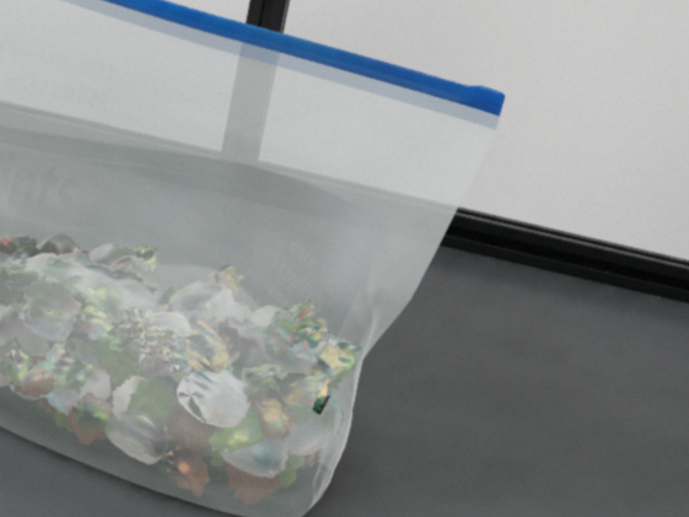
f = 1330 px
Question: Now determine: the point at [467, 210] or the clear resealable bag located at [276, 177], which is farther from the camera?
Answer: The point at [467, 210].

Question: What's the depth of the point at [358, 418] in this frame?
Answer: 530 millimetres.

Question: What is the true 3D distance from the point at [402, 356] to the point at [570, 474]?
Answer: 106 millimetres.

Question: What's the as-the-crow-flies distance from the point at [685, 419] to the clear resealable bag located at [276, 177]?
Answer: 272 millimetres.

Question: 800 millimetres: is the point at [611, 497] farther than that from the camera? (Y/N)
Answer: N.

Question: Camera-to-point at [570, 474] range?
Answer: 524 millimetres.

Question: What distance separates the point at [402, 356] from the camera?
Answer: 600 millimetres.

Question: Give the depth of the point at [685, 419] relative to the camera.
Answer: 602 millimetres.

